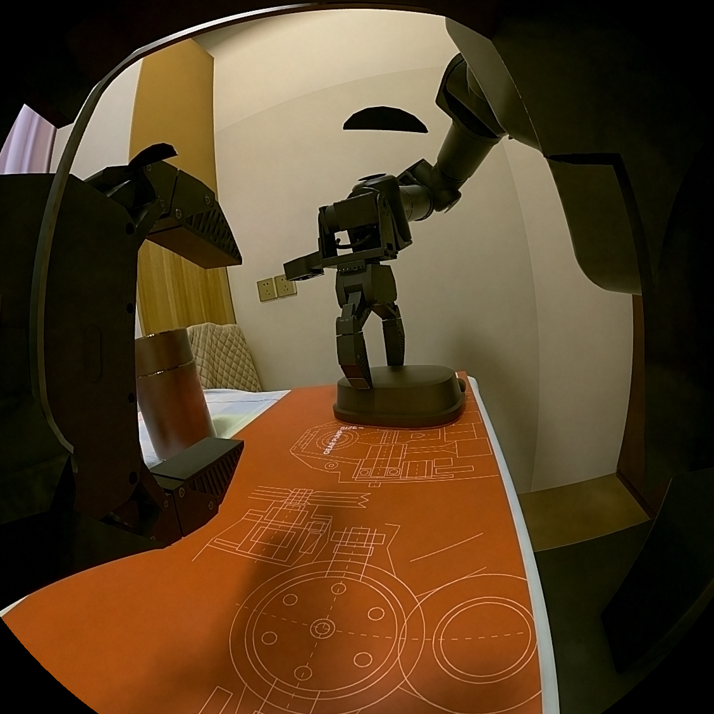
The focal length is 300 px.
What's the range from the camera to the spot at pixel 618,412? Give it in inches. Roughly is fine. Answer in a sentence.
The spot at pixel 618,412 sits 36in from the camera.

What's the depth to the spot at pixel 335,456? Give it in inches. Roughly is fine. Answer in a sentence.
The estimated depth of the spot at pixel 335,456 from the camera is 13in.

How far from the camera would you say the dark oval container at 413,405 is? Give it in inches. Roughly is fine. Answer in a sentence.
The camera depth at the dark oval container at 413,405 is 14in.

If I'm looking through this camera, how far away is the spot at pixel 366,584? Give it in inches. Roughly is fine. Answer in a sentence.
The camera's distance to the spot at pixel 366,584 comes out to 6in.

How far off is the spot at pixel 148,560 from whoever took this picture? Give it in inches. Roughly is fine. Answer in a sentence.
The image puts the spot at pixel 148,560 at a depth of 7in.

